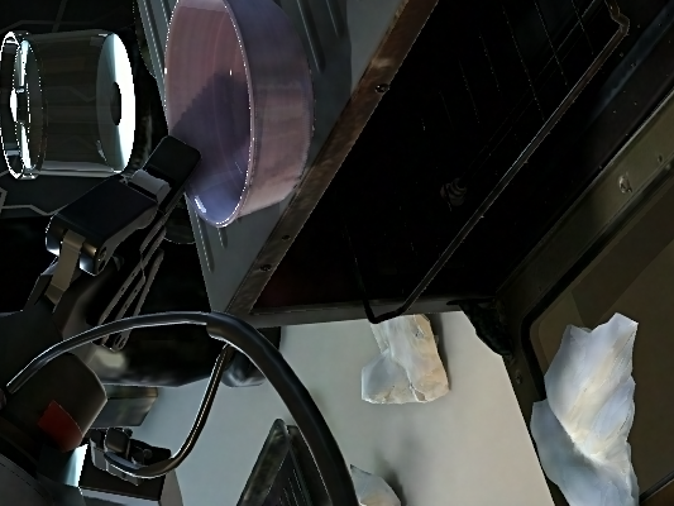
Measure how much further back the whitish scrap at (412, 339) is relative to the crumpled cloth at (584, 442). Measure in inches. No need to be exact. Number only.
14

I need to know which is nearer the camera, the pink bowl at (238, 128) or the oven rack at (610, 3).
oven rack

Is pixel (273, 87) nearer to the point the photo was taken from than pixel (214, 332)? Return a boolean.
False

Depth estimate for pixel (262, 74), please. Measure in inches. No need to be exact. Number only.
28

What distance separates pixel (373, 216) from the camera in inches? No need to be exact. Number only.
39

Does pixel (194, 253) appear closer to the camera than pixel (498, 44) in this picture? Return a boolean.
False

What's the camera depth reading for pixel (445, 65) in inches? No need to be exact. Number only.
41

